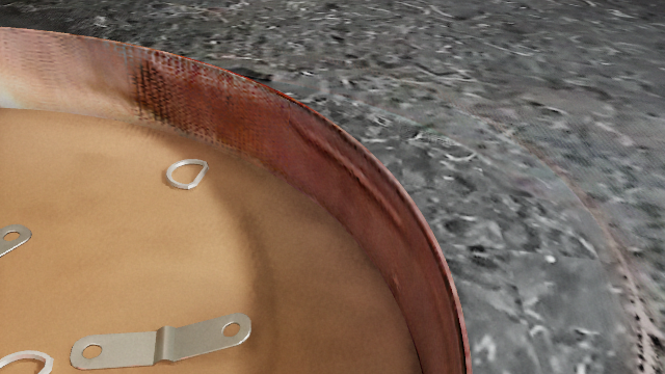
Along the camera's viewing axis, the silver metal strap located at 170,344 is 12.2 centimeters out.
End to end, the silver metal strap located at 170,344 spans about 3.6 centimeters.
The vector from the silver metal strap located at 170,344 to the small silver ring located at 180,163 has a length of 6.6 centimeters.
